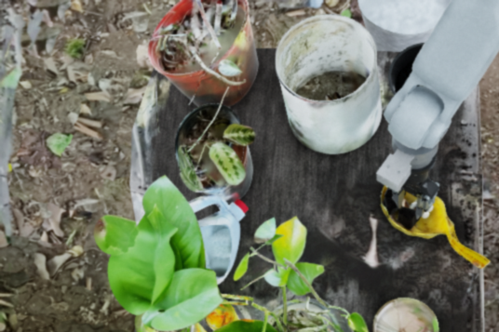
Between the large red pot near x=206, y=63 and the yellow scoop near x=440, y=227, the distance is 0.5 meters.
The physical length of the white bucket near x=347, y=69 comes to roughly 0.3 meters.
In this image, the depth of the white bucket near x=347, y=69 is roughly 2.2 meters.
